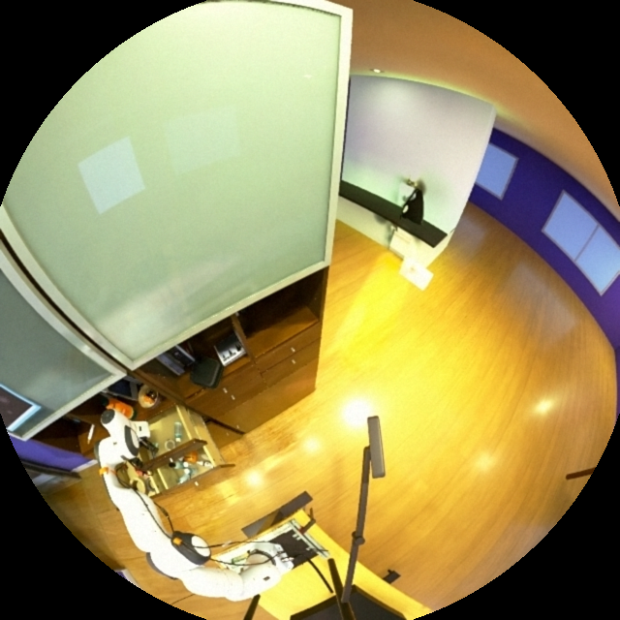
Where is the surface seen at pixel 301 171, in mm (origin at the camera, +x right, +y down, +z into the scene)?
(-18, -302, 428)

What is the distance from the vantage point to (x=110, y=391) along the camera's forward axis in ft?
1.962

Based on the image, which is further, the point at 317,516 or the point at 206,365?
the point at 317,516

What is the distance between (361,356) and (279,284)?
1.642 m

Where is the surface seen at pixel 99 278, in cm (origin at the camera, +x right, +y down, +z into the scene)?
(-40.1, -6.0, 29.2)

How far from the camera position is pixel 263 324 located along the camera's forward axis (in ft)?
3.262

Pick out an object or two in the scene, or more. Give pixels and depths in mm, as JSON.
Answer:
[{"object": "drawer", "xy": [290, 368], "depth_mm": 1157}]

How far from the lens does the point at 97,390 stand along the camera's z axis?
1.365 feet

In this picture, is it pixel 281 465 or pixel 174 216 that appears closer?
pixel 174 216

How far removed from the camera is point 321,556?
599 millimetres

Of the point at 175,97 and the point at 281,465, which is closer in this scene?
the point at 175,97

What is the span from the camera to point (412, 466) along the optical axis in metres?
1.444

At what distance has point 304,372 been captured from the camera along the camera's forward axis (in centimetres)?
134.0

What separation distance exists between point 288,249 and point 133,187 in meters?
0.404

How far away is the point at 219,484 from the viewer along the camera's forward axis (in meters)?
1.332

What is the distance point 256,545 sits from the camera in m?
0.605

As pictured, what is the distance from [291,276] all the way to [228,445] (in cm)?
164.0

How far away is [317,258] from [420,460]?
6.233 ft
